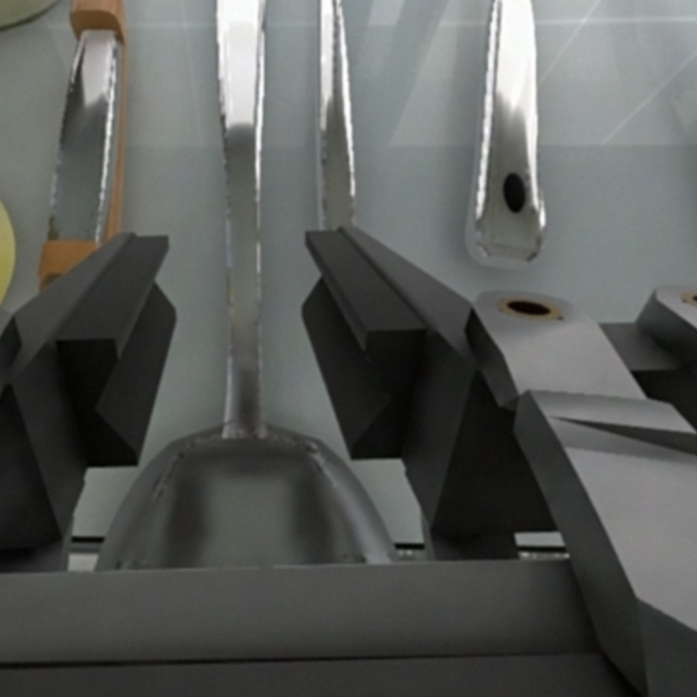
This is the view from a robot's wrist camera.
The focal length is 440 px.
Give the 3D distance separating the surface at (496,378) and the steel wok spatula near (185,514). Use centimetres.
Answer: Approx. 12.4 centimeters.
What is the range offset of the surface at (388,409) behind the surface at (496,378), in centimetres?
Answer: Approx. 2.1 centimeters.
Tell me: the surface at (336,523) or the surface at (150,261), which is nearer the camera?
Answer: The surface at (150,261).
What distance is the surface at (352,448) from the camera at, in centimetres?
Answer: Approx. 6.6 centimeters.
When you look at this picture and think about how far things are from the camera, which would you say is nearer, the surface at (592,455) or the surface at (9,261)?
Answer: The surface at (592,455).
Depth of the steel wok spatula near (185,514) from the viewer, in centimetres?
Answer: Approx. 13.2 centimeters.
